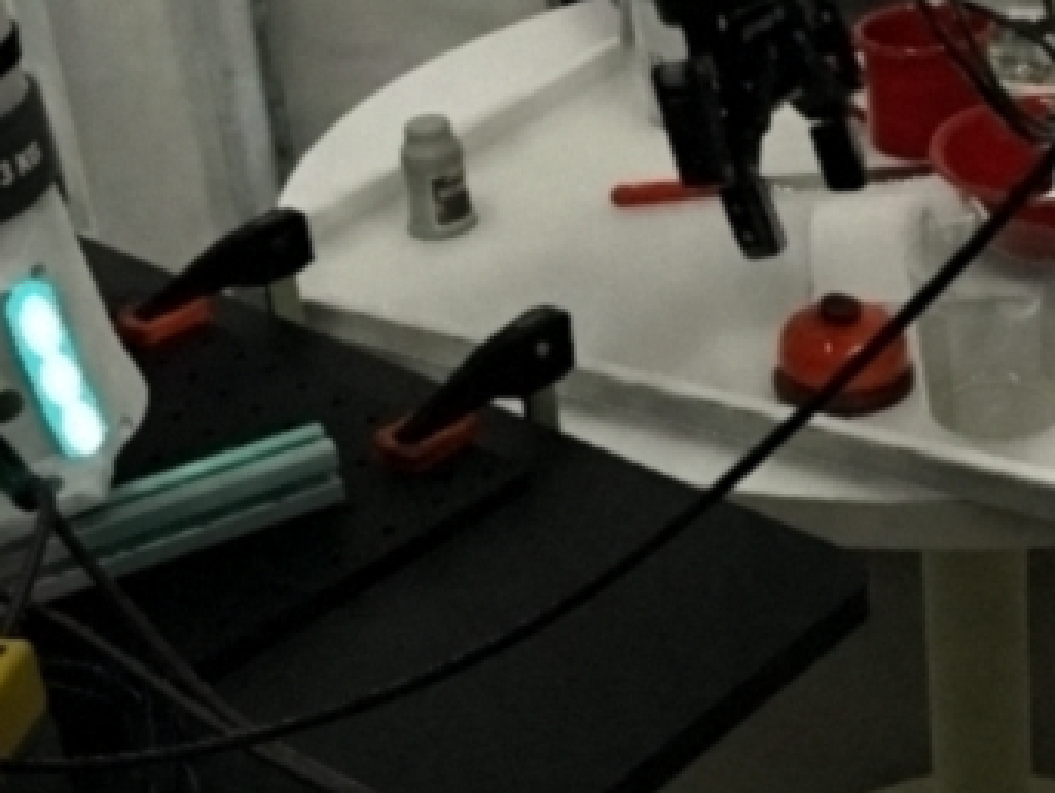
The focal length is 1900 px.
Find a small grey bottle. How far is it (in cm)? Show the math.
Position in the image: (424, 161)
Edge pixels: (432, 114), (444, 239)
Size in the image = √((444 − 432)² + (239 − 114)²) = 126 px
True size ≈ 7.7 cm
Depth = focal length × true size / size in the image = 1900 × 7.7 / 126 = 116.1 cm
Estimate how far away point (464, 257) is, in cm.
114.2
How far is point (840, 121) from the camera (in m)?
0.955
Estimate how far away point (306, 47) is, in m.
2.113
